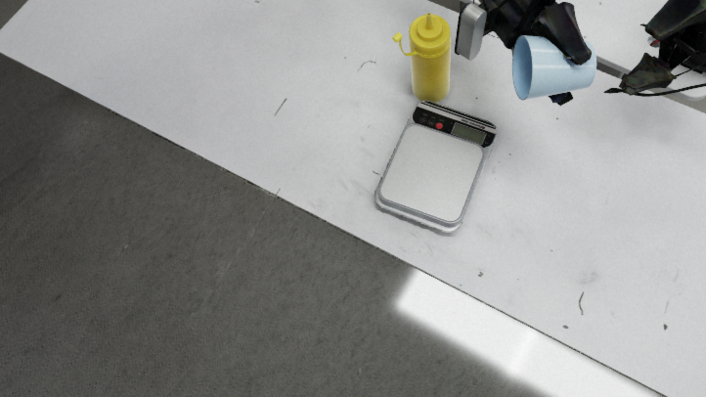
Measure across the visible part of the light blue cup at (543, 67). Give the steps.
Real size ≈ 10.3 cm
Edges: (512, 67), (596, 67)
Apparent size = 596 − 512 = 84 px
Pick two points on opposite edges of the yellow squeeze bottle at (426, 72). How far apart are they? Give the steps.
Real size ≈ 6.0 cm
Edges: (411, 72), (449, 72)
Apparent size = 449 − 411 = 38 px
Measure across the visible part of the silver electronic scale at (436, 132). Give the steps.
Real size ≈ 14.4 cm
Edges: (395, 148), (479, 182)
Apparent size = √((479 − 395)² + (182 − 148)²) = 91 px
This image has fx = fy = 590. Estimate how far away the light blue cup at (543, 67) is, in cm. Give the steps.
Depth = focal length × real size / apparent size = 590 × 10.3 / 84 = 72.3 cm
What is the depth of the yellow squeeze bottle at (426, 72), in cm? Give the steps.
Depth = focal length × real size / apparent size = 590 × 6.0 / 38 = 93.2 cm
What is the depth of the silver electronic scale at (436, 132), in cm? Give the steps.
Depth = focal length × real size / apparent size = 590 × 14.4 / 91 = 93.4 cm
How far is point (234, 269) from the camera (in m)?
0.83
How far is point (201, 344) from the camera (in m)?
0.79
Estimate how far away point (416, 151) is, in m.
0.95
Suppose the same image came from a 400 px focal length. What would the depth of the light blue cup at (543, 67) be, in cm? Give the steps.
Depth = focal length × real size / apparent size = 400 × 10.3 / 84 = 49.0 cm
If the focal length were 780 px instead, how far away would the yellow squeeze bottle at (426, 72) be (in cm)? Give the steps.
Depth = focal length × real size / apparent size = 780 × 6.0 / 38 = 123.2 cm
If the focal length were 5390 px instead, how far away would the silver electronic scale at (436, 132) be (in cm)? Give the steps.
Depth = focal length × real size / apparent size = 5390 × 14.4 / 91 = 852.9 cm
